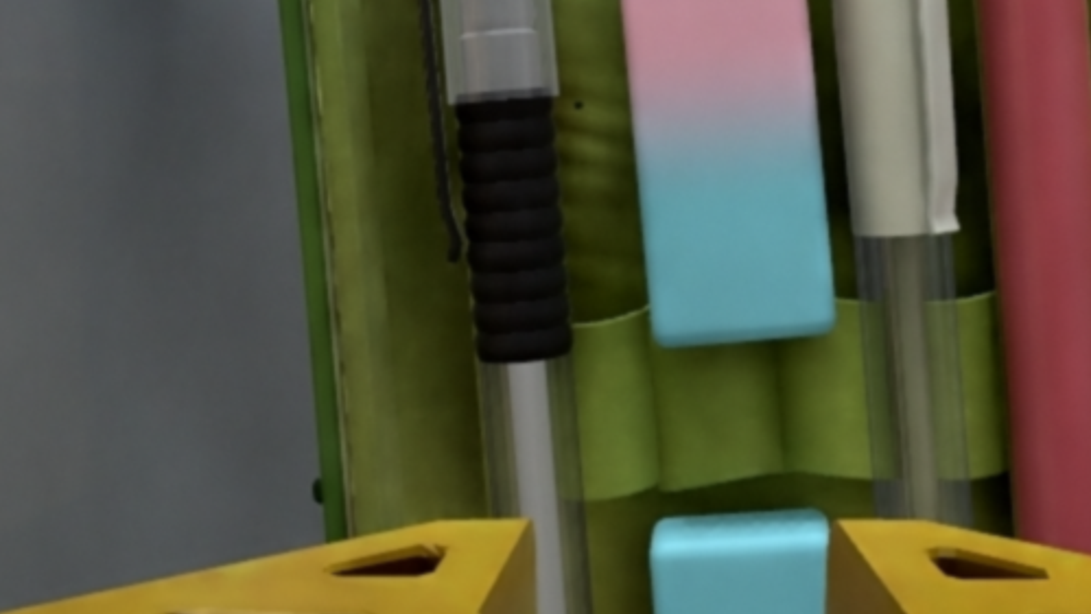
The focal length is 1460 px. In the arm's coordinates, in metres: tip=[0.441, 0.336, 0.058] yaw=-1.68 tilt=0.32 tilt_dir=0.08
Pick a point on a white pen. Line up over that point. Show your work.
White pen: pixel (893, 108)
Where the gripper would land: (700, 373)
Gap right in the image: about 0.020 m
Gap up in the image: about 0.029 m
Image right, in the arm's axes = (cos(yaw), sin(yaw)) = (cos(-1.68), sin(-1.68)) = (-0.109, -0.994)
Image up, in the arm's axes = (-sin(yaw), cos(yaw)) = (0.994, -0.109)
Move = gap right * image right + gap up * image up = 0.020 * (-0.109, -0.994) + 0.029 * (0.994, -0.109) = (0.027, -0.023) m
Target = tip + move = (0.441, 0.336) + (0.027, -0.023) = (0.468, 0.313) m
Distance to move = sqrt(0.027^2 + (-0.023)^2) = 0.035 m
Lined up before the move (within 0.02 m)? 0.035 >= 0.02, so no
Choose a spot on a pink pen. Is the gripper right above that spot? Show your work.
Pink pen: pixel (1087, 508)
Where the gripper would land: (700, 373)
Gap right in the image: about 0.040 m
Gap up in the image: about -0.012 m
Image right, in the arm's axes = (cos(yaw), sin(yaw)) = (cos(-1.68), sin(-1.68)) = (-0.109, -0.994)
Image up, in the arm's axes = (-sin(yaw), cos(yaw)) = (0.994, -0.109)
Move = gap right * image right + gap up * image up = 0.040 * (-0.109, -0.994) + (-0.012) * (0.994, -0.109) = (-0.016, -0.038) m
Target = tip + move = (0.441, 0.336) + (-0.016, -0.038) = (0.425, 0.298) m
Distance to move = sqrt((-0.016)^2 + (-0.038)^2) = 0.041 m
Lined up (within 0.02 m)? 0.041 >= 0.02, so no
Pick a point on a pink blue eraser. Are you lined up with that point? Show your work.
Pink blue eraser: pixel (691, 121)
Where the gripper would land: (700, 373)
Gap right in the image: about -0.001 m
Gap up in the image: about 0.028 m
Image right, in the arm's axes = (cos(yaw), sin(yaw)) = (cos(-1.68), sin(-1.68)) = (-0.109, -0.994)
Image up, in the arm's axes = (-sin(yaw), cos(yaw)) = (0.994, -0.109)
Move = gap right * image right + gap up * image up = -0.001 * (-0.109, -0.994) + 0.028 * (0.994, -0.109) = (0.028, -0.002) m
Target = tip + move = (0.441, 0.336) + (0.028, -0.002) = (0.469, 0.334) m
Distance to move = sqrt(0.028^2 + (-0.002)^2) = 0.028 m
Lined up (within 0.02 m)? 0.028 >= 0.02, so no
